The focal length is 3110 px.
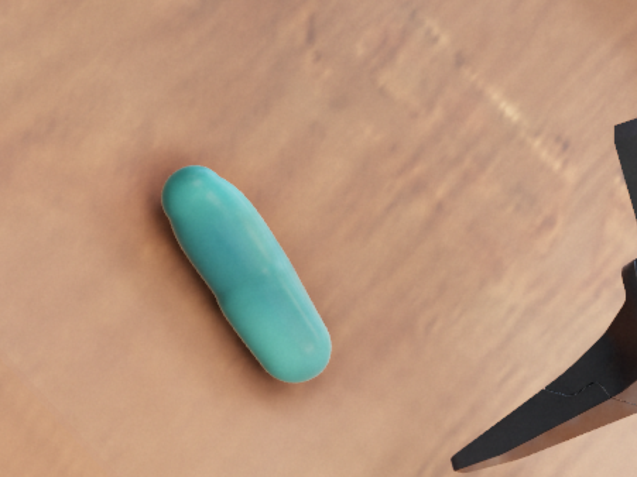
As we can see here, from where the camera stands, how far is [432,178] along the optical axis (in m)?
0.956

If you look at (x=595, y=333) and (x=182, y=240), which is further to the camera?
(x=595, y=333)

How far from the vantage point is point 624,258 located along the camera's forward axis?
0.982 meters

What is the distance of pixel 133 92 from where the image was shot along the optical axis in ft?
2.994

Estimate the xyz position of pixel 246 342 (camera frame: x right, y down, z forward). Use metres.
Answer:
(-0.021, 0.030, 0.892)

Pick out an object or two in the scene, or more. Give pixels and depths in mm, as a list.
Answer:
- teal toy cucumber (274,291): 885 mm

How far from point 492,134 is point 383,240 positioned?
0.059 meters

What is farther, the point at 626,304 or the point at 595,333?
the point at 595,333

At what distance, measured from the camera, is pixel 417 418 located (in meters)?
0.922

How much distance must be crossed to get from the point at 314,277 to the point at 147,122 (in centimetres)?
6.8

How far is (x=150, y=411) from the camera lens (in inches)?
34.58

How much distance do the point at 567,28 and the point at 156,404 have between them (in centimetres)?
21.0

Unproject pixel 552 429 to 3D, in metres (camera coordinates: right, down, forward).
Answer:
(0.062, 0.051, 0.826)

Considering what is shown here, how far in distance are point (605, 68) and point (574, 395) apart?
0.688 ft

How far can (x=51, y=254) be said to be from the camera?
88.0 centimetres

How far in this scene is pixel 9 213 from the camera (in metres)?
0.878

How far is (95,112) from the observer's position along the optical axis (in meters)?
0.904

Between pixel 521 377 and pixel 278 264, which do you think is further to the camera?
pixel 521 377
